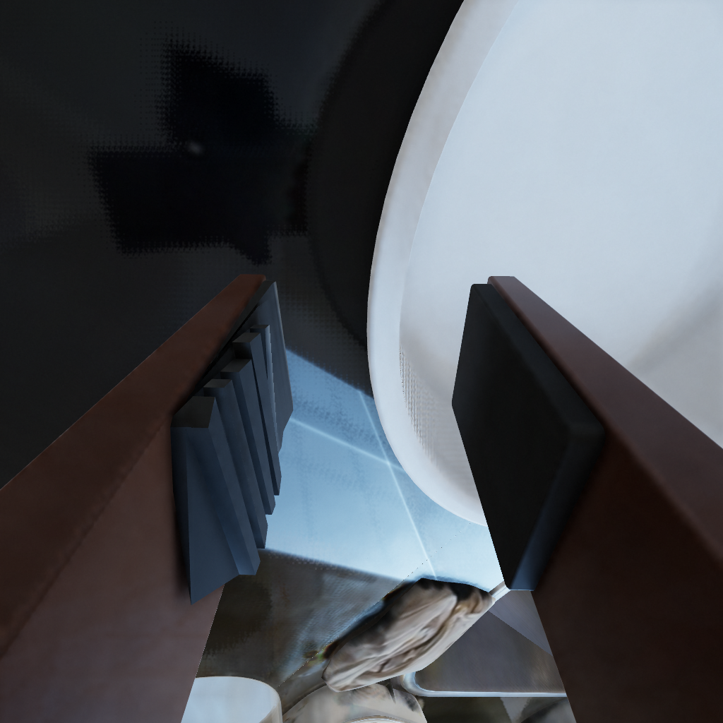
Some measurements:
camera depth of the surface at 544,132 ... 0.102 m
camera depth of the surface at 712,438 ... 0.141 m
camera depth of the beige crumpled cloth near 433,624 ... 0.241 m
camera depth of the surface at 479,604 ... 0.253 m
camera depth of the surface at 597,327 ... 0.147 m
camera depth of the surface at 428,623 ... 0.239 m
